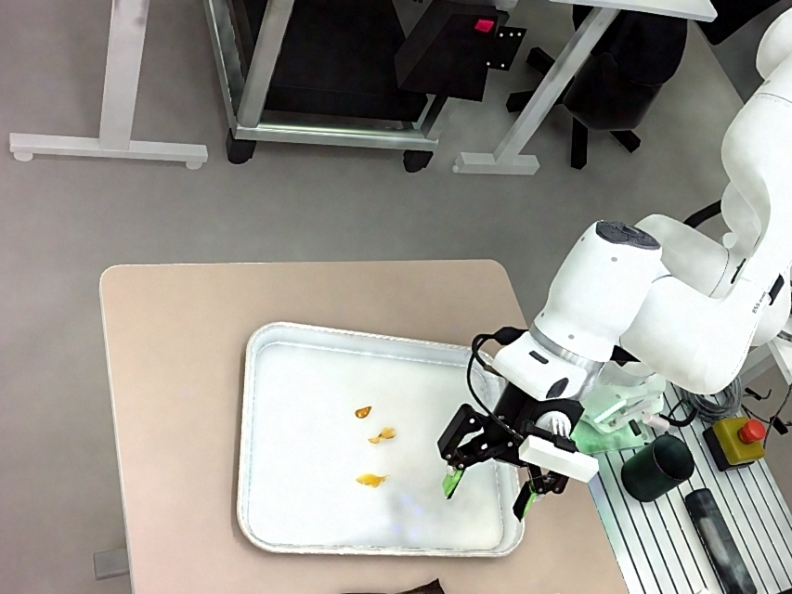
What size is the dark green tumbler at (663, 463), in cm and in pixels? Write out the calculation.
Physical size ≈ 12.4 cm
Edge pixels: (625, 489), (688, 447)
Size in pixels = √((688 - 625)² + (489 - 447)²) = 76 px
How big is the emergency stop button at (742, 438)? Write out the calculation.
Physical size ≈ 10.5 cm
Edge pixels: (711, 453), (765, 429)
Size in pixels = √((765 - 711)² + (453 - 429)²) = 59 px
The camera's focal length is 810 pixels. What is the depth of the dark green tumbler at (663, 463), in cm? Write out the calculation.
Depth = focal length · physical size / size in pixels = 810 · 12.4 / 76 = 132.2 cm
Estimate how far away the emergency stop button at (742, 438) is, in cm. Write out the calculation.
Depth = focal length · physical size / size in pixels = 810 · 10.5 / 59 = 144.2 cm
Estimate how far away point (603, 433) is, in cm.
137.1
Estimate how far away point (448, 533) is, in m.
1.018
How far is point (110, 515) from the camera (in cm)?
171.0
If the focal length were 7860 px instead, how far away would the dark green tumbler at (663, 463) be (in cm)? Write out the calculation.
Depth = focal length · physical size / size in pixels = 7860 · 12.4 / 76 = 1282.4 cm
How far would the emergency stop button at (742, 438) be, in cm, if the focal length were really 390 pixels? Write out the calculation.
Depth = focal length · physical size / size in pixels = 390 · 10.5 / 59 = 69.4 cm
